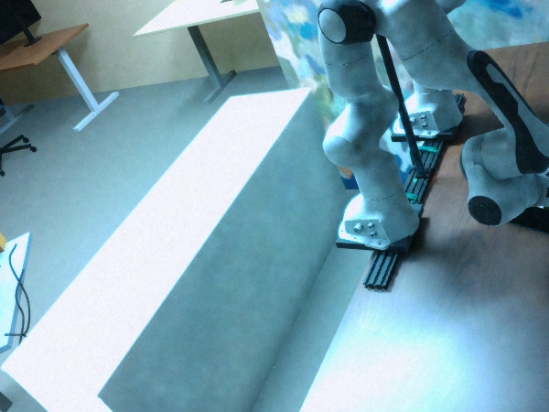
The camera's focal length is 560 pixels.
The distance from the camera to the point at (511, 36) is 2.17m.
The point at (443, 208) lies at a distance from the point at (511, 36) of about 0.98m.
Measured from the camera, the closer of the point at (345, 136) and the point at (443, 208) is the point at (345, 136).
